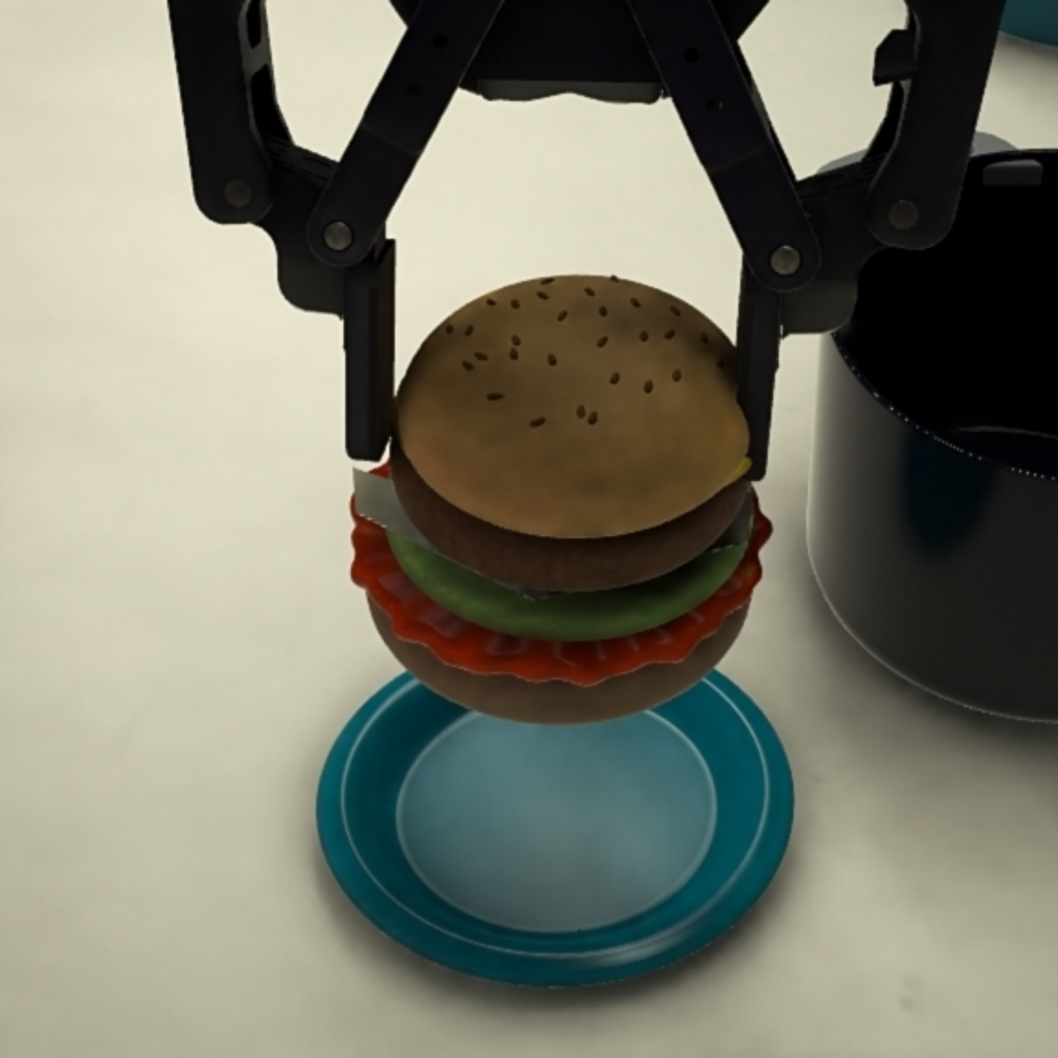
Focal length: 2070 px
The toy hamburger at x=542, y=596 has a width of 7.8 cm.
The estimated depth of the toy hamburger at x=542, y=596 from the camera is 37.4 cm.
